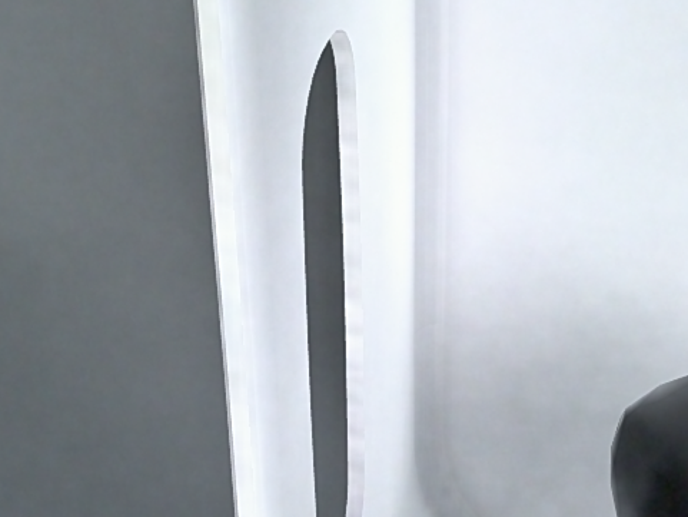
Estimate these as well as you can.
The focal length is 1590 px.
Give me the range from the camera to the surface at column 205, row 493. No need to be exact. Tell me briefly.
The surface at column 205, row 493 sits about 0.27 m away.

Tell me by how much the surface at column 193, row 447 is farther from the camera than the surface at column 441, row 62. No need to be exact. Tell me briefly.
0.04 m.

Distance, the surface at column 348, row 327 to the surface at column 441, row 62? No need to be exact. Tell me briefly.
0.05 m or so.

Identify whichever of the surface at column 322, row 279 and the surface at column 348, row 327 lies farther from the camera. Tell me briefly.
I think the surface at column 322, row 279.

